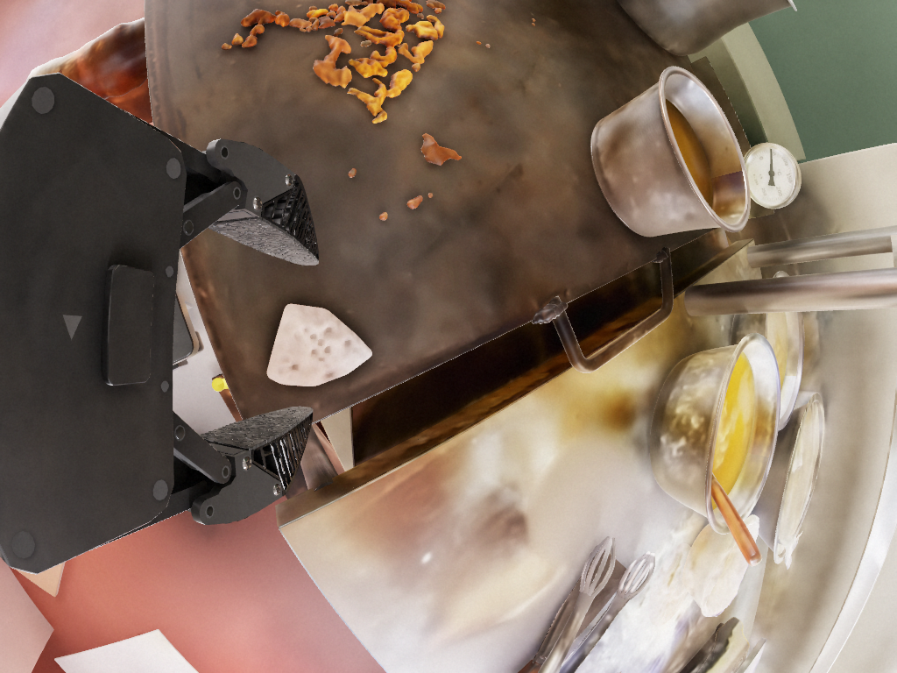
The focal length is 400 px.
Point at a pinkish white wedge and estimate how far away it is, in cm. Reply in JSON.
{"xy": [303, 360], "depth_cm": 21.1}
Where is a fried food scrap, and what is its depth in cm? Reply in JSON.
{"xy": [400, 80], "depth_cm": 24.0}
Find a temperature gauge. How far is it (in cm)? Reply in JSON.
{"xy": [767, 171], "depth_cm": 38.0}
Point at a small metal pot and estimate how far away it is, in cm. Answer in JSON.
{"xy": [676, 124], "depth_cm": 30.8}
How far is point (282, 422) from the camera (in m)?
0.155
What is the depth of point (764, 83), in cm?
56.5
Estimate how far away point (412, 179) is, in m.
0.251
